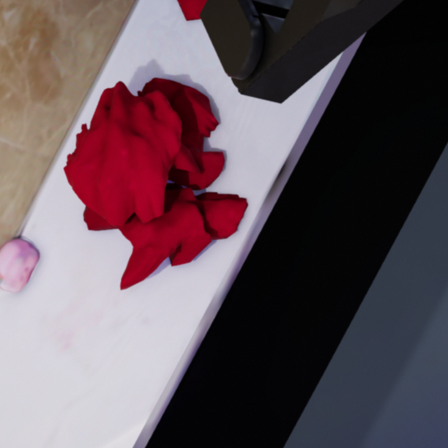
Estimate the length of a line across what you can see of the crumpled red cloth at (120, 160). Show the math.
Physical span: about 19.6 cm
Endpoints: (106, 219), (137, 96)
Span in the image = sqrt((137 - 106)^2 + (219 - 96)^2) = 127 px
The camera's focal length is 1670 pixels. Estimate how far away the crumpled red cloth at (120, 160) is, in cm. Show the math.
Distance = focal length * physical span / span in the image = 1670 * 19.6 / 127 = 257.7 cm
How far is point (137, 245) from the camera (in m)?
2.479
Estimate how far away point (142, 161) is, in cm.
245.8
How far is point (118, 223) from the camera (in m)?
2.470
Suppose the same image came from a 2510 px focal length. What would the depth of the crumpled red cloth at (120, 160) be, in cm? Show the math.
Distance = focal length * physical span / span in the image = 2510 * 19.6 / 127 = 387.4 cm
